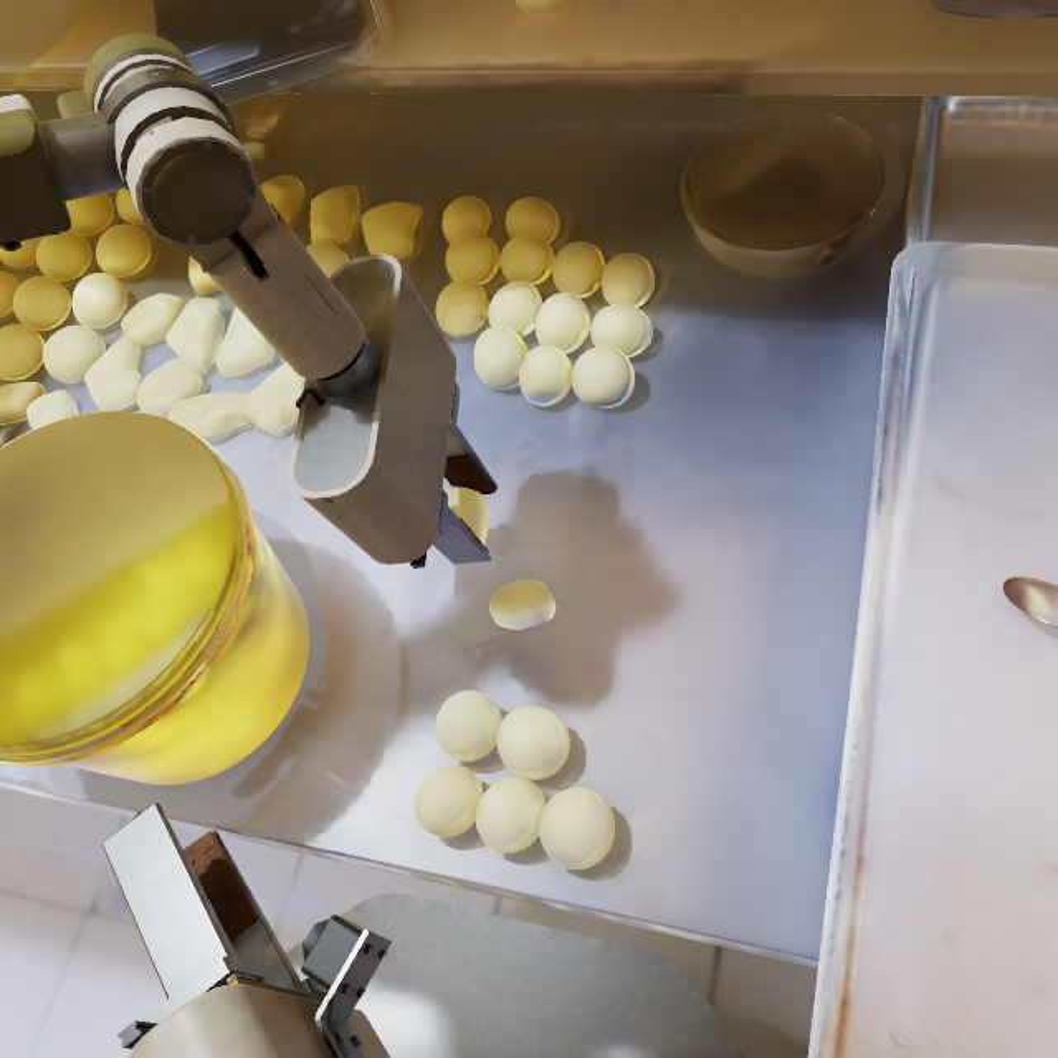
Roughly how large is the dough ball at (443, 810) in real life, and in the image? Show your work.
True size ≈ 4.3 cm
Opposite edges: (437, 836), (456, 765)
Size in pixels = sqrt((456 - 437)^2 + (836 - 765)^2) = 73 px
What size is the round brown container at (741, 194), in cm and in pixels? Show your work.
True size ≈ 15.4 cm
Opposite edges: (697, 234), (876, 145)
Size in pixels = sqrt((876 - 697)^2 + (234 - 145)^2) = 200 px
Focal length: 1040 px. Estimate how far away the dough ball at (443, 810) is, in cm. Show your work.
Distance from the camera = focal length * true size / size in pixels = 1040 * 4.3 / 73 = 61.3 cm
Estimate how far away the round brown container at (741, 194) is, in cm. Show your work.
Distance from the camera = focal length * true size / size in pixels = 1040 * 15.4 / 200 = 80.1 cm
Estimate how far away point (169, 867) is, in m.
0.413
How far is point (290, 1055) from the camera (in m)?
0.349
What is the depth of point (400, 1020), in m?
1.054
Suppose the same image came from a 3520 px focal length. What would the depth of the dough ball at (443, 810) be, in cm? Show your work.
Distance from the camera = focal length * true size / size in pixels = 3520 * 4.3 / 73 = 207.3 cm
